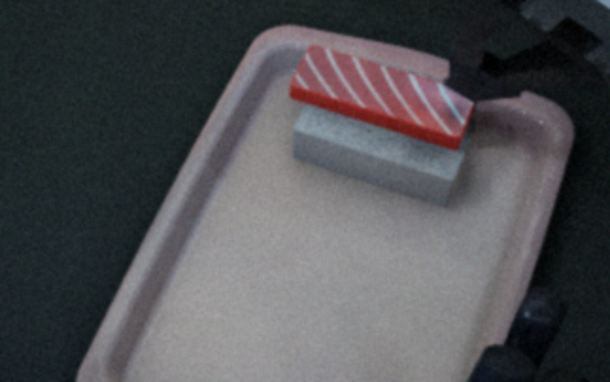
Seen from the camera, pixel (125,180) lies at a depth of 0.572 metres.
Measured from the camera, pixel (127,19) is 0.625 metres away.
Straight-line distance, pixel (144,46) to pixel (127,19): 0.019 metres.
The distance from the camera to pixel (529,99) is 0.587 metres.
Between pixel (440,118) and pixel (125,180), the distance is 0.139 metres.
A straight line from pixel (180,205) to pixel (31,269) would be 0.069 metres long.
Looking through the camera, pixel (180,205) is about 0.548 metres away.
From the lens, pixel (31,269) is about 0.545 metres away.
